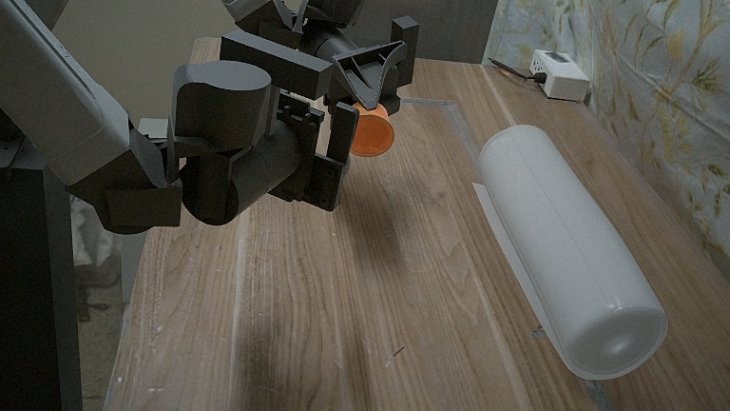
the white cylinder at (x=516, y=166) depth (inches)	40.3
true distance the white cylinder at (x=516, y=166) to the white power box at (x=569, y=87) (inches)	20.3
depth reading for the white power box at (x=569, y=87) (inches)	58.0
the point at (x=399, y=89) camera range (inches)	56.1
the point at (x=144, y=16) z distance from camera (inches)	102.4
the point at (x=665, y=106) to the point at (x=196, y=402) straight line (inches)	30.3
